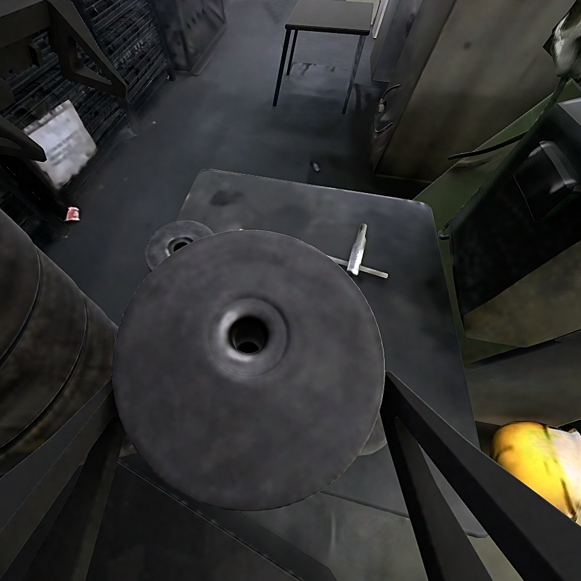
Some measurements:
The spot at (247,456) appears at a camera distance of 9.0 cm.
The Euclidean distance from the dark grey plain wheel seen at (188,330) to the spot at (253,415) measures 3.6 cm.
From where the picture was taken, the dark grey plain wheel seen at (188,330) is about 10.2 cm away.
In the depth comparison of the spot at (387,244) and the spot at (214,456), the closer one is the spot at (214,456).
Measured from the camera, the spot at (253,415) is 9.4 cm away.
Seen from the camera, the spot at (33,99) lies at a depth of 75.8 cm.
